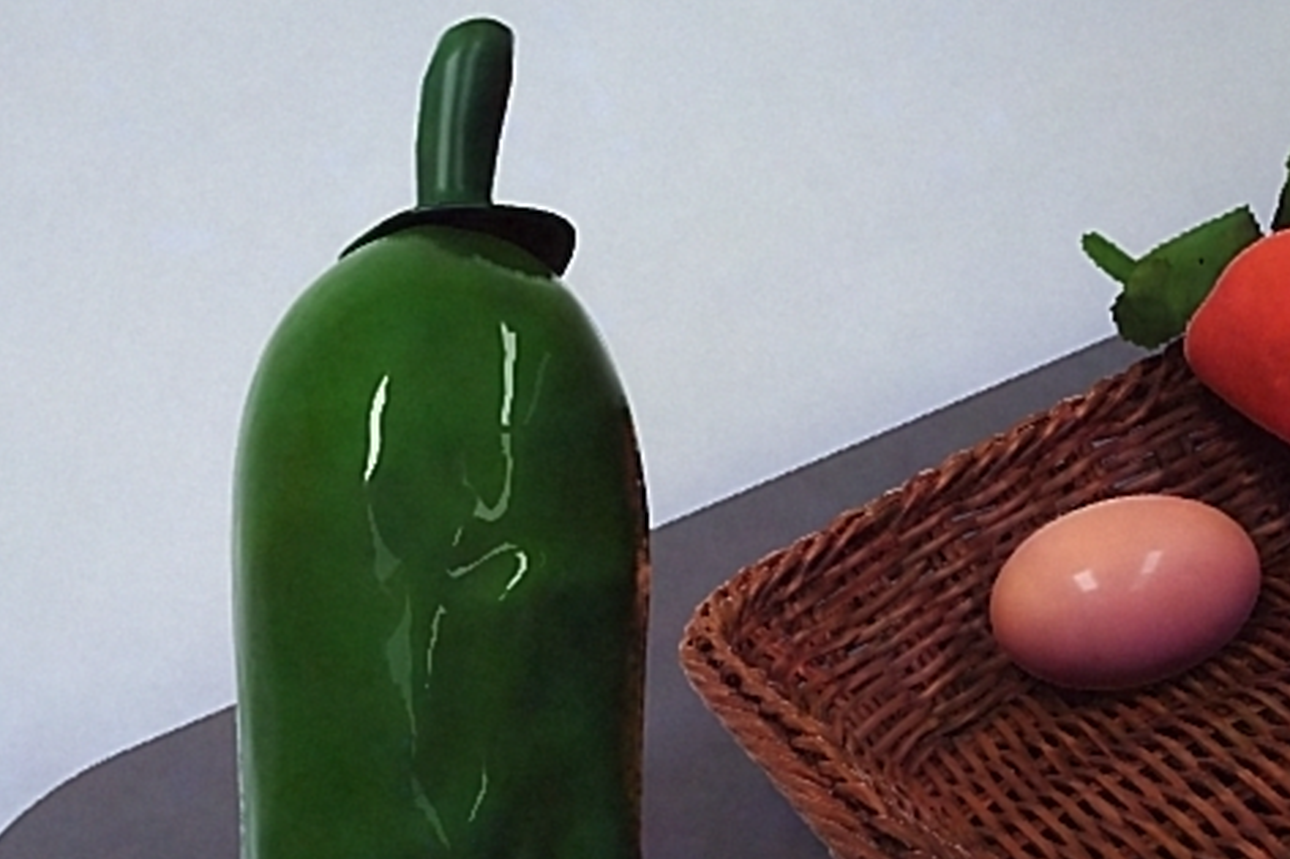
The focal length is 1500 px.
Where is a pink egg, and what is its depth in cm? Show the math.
Position in the image: (1048, 606)
Endpoints: (1096, 505), (1154, 681)
Apparent size = √((1154 − 1096)² + (681 − 505)²) = 185 px
Real size ≈ 4.2 cm
Depth = focal length × real size / apparent size = 1500 × 4.2 / 185 = 34.1 cm
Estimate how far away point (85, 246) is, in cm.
62.8
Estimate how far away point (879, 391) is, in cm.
60.7
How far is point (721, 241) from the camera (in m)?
0.592
